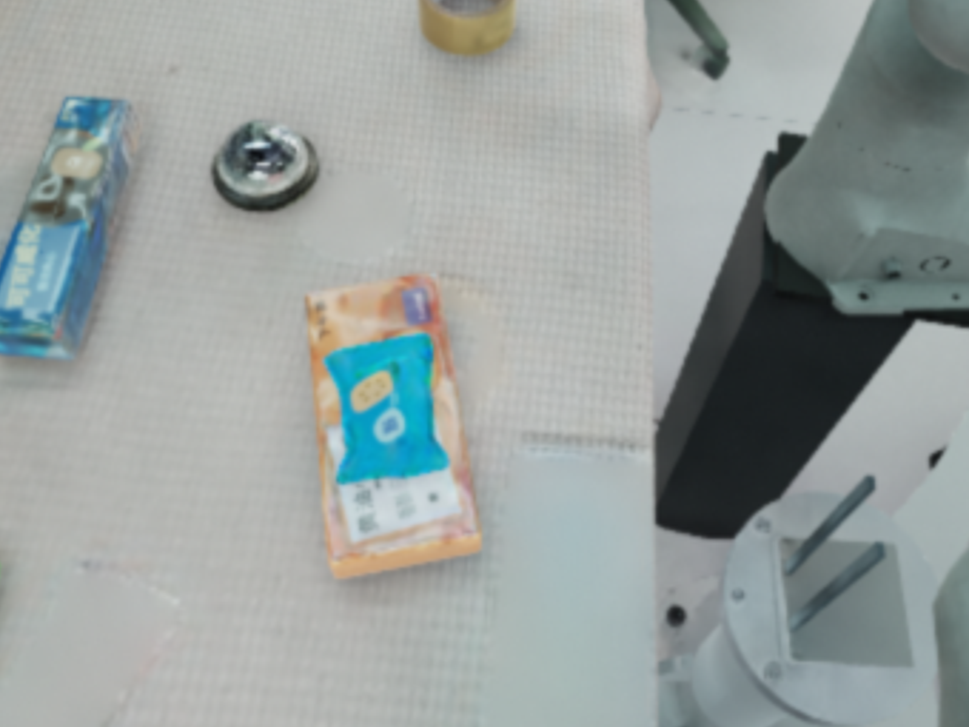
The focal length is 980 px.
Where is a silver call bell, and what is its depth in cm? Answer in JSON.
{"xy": [266, 155], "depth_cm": 78.2}
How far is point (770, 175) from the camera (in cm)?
88.0
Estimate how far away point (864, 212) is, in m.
0.743
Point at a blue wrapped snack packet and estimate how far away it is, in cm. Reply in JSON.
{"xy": [374, 380], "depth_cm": 67.2}
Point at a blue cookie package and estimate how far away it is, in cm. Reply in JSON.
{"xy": [38, 269], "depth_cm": 70.5}
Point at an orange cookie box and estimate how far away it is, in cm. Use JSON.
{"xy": [363, 528], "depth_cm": 63.3}
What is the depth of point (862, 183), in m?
0.732
